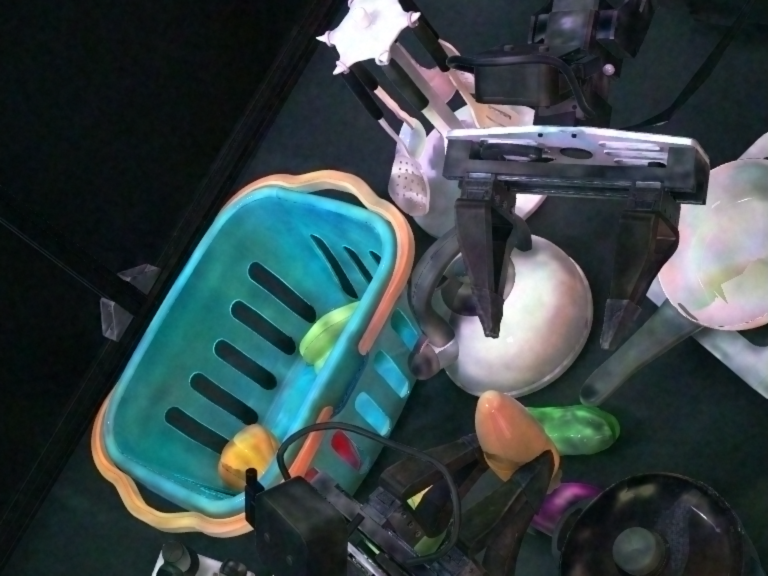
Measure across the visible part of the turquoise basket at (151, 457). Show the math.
Real size ≈ 27.0 cm
Opposite edges: (179, 531), (378, 197)
Size in pixels = sqrt((378 - 179)^2 + (531 - 197)^2) = 389 px
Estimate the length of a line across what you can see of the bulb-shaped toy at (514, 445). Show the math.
Real size ≈ 3.8 cm
Opposite edges: (492, 469), (538, 422)
Size in pixels = sqrt((538 - 492)^2 + (469 - 422)^2) = 66 px
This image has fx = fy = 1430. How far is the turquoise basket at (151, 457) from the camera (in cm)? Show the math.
Distance = focal length * real size / size in pixels = 1430 * 27.0 / 389 = 99.3 cm
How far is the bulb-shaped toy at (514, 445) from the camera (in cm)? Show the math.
Distance = focal length * real size / size in pixels = 1430 * 3.8 / 66 = 82.3 cm
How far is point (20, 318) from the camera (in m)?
1.191
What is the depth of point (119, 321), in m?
1.240
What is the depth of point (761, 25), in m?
1.058
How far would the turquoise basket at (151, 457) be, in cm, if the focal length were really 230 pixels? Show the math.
Distance = focal length * real size / size in pixels = 230 * 27.0 / 389 = 16.0 cm
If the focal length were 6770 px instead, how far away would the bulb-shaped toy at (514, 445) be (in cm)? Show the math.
Distance = focal length * real size / size in pixels = 6770 * 3.8 / 66 = 389.8 cm
